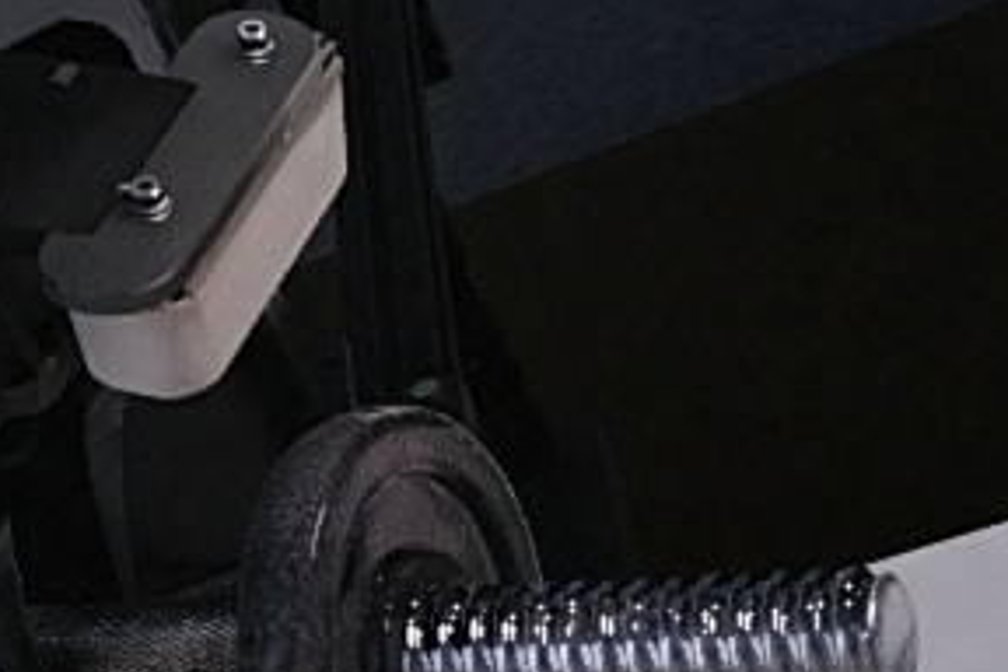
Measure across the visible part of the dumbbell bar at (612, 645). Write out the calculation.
Real span ≈ 9.1 cm
Edge pixels: (403, 651), (916, 638)
Apparent span = √((916 − 403)² + (651 − 638)²) = 513 px
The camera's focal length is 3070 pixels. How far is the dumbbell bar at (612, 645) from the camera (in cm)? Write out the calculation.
Distance = focal length × real span ÷ apparent span = 3070 × 9.1 ÷ 513 = 54.5 cm
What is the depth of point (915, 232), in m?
2.239
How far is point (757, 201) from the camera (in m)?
2.358
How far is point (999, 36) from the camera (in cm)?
240.1
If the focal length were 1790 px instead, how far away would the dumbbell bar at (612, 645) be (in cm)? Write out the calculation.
Distance = focal length × real span ÷ apparent span = 1790 × 9.1 ÷ 513 = 31.8 cm
